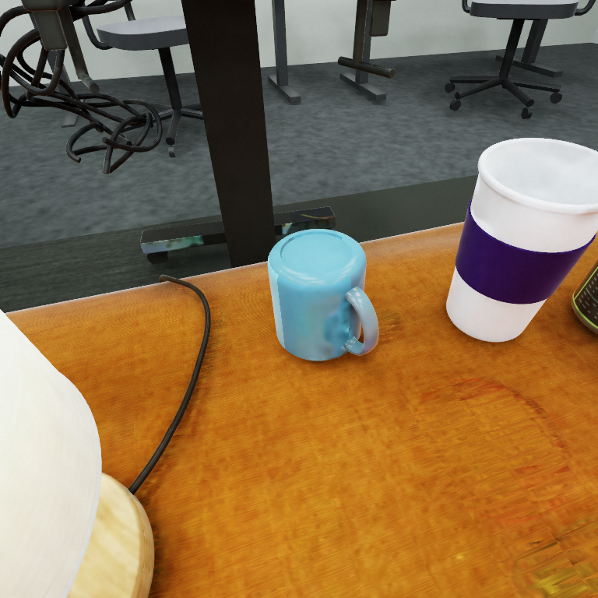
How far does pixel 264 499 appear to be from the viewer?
0.261 metres

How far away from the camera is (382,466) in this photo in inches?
10.88

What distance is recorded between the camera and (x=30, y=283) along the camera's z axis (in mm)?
1132

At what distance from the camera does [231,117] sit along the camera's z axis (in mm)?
511

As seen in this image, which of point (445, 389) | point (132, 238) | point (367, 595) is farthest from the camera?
point (132, 238)

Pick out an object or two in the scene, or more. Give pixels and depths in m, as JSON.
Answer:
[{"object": "lamp power cord", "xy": [190, 388], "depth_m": 0.316}, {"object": "blue mug", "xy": [306, 321], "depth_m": 0.307}]

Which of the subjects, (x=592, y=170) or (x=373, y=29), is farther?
(x=373, y=29)

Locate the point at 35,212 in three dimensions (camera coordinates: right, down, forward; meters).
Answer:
(-0.973, -0.320, 1.443)

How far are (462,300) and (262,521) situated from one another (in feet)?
0.766

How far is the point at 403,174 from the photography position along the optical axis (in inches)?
65.24

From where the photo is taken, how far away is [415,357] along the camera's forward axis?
1.126 feet

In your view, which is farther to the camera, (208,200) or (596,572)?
(208,200)

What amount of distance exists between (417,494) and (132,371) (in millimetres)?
248

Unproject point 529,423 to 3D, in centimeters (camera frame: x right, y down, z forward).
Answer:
(17.5, 9.4, 29.6)

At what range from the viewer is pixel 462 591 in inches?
8.86

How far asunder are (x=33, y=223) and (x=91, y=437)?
60.88 inches

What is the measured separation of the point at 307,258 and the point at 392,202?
126.3 centimetres

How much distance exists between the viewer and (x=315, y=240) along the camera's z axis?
0.323 metres
